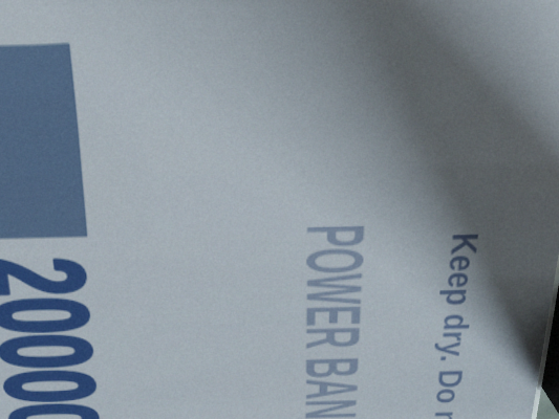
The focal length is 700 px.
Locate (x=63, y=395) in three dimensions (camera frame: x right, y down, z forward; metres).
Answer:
(-0.019, 0.017, 0.061)

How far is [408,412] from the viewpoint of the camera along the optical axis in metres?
0.064

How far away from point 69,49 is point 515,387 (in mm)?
47

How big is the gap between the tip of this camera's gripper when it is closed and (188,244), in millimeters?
25

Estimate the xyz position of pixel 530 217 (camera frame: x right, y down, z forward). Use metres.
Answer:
(0.020, 0.001, 0.057)

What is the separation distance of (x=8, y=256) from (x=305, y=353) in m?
0.026

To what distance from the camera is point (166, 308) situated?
5.8 cm

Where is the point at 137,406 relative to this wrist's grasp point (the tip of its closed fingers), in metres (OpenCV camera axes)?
(-0.004, 0.013, -0.019)

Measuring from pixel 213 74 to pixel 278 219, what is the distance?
13mm

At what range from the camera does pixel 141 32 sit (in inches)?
1.95

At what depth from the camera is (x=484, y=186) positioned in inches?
2.18

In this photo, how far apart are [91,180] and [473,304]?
0.033 m

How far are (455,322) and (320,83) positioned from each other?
2.4cm

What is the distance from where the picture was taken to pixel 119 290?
0.057m

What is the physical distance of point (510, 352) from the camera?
0.062 m

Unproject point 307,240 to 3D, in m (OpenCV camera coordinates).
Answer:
(0.002, 0.003, 0.056)

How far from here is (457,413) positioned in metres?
0.064

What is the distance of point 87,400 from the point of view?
6.2 cm

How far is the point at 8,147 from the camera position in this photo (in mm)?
52
